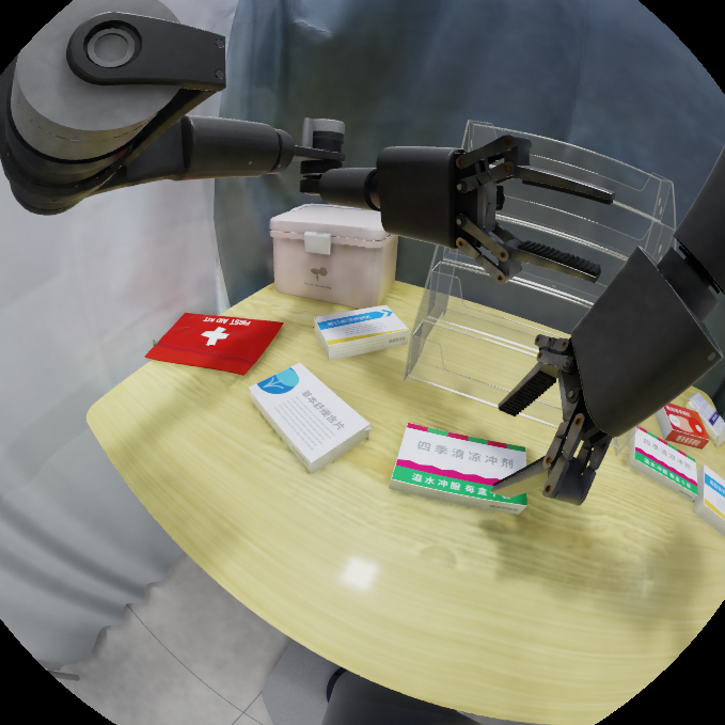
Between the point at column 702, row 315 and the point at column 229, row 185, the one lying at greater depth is the point at column 229, row 185.
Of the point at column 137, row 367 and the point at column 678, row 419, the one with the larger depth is the point at column 137, row 367.
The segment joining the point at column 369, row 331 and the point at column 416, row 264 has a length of 10.7 in.
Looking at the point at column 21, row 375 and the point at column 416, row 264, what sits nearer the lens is the point at column 21, row 375.
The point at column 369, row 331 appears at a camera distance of 17.1 in.
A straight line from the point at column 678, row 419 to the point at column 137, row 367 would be 36.4 in long.
